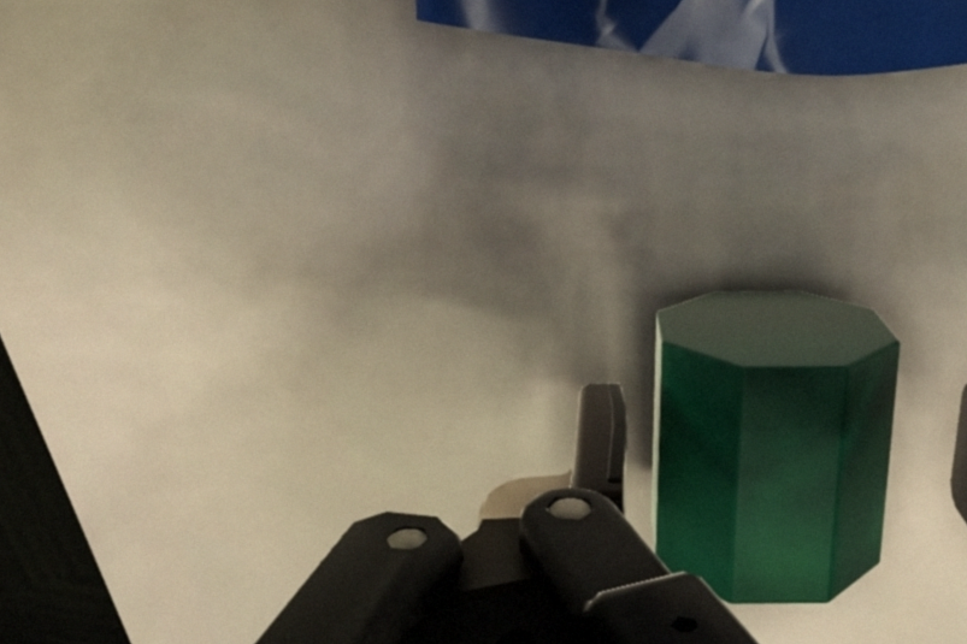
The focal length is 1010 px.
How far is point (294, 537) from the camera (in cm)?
19.7
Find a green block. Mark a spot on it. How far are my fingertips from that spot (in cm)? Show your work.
Where the fingertips would meet: pixel (783, 426), depth: about 16.7 cm
Green block: pixel (759, 407), depth: about 14.7 cm
Forward = object depth - fingertip depth = 14.7 - 16.7 = -2.0 cm
Right of the fingertips: about -0.8 cm
Down from the fingertips: about -0.6 cm
Distance = sqrt(forward^2 + right^2 + down^2) = sqrt((-2.0)^2 + (-0.8)^2 + (-0.6)^2) = 2.2 cm
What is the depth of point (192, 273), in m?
0.18
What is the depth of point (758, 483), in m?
0.15
